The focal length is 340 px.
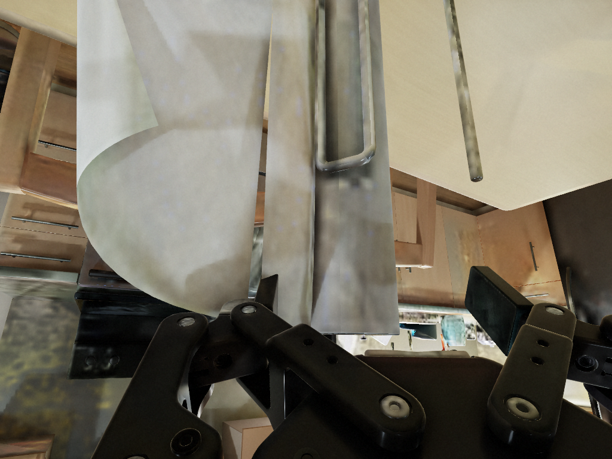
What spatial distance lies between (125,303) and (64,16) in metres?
1.145

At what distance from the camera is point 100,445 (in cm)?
6.6

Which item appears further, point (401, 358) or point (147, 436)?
point (401, 358)

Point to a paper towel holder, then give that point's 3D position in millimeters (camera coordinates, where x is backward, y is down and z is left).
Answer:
[364,156], at (-154, -33, -26)

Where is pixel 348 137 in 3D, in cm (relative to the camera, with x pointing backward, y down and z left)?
(-16.8, -4.5, -2.1)

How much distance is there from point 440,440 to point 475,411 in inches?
0.51

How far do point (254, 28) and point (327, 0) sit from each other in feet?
0.161

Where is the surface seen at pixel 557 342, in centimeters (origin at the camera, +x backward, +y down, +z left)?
(-8.8, 2.9, -6.5)

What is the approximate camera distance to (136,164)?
134mm

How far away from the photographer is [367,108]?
16.1 cm

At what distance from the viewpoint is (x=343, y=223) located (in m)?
0.155

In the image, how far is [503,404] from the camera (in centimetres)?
6.9

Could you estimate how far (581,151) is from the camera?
52.1 centimetres

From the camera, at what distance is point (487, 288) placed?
0.139 metres

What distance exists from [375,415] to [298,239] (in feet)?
0.302

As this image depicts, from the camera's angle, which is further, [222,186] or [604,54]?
[604,54]

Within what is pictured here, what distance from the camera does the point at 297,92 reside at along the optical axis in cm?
17.7

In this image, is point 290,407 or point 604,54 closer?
point 290,407
